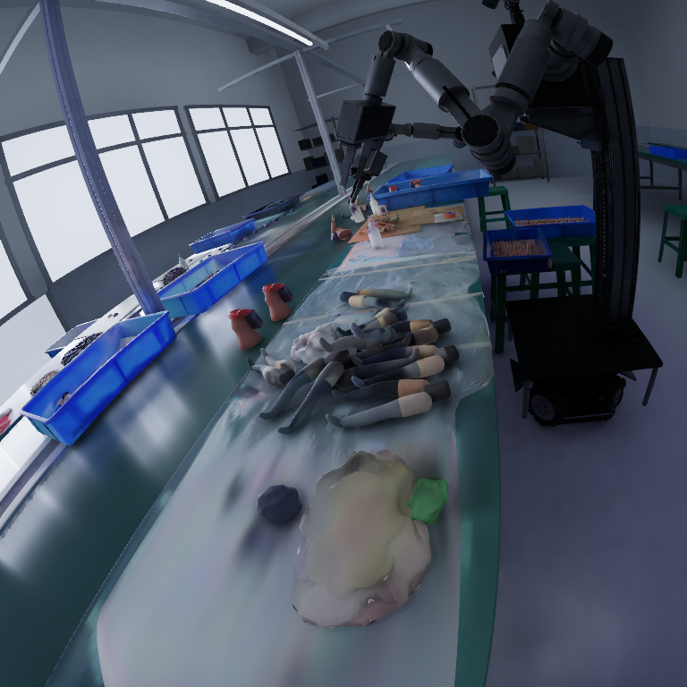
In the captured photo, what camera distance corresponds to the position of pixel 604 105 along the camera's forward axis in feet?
1.887

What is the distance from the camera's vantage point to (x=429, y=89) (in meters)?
0.445

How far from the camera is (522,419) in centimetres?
118.6

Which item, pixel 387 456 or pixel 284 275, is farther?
pixel 284 275

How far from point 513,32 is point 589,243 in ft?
4.123

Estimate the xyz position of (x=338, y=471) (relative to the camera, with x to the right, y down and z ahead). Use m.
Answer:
(-0.005, 0.131, 0.335)

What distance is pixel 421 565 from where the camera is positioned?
0.228 meters

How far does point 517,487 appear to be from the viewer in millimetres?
963

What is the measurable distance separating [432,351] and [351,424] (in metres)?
0.144

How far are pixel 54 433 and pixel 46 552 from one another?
29.4 centimetres

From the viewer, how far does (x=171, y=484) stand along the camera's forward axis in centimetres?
37.9

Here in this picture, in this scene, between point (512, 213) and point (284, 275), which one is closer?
point (284, 275)

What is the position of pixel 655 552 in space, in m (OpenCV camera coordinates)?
(0.895, 0.599, 0.567)

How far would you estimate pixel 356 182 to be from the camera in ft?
3.548

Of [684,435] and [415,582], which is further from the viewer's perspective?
[684,435]

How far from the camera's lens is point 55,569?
0.285 metres

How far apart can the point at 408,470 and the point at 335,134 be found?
0.580 meters
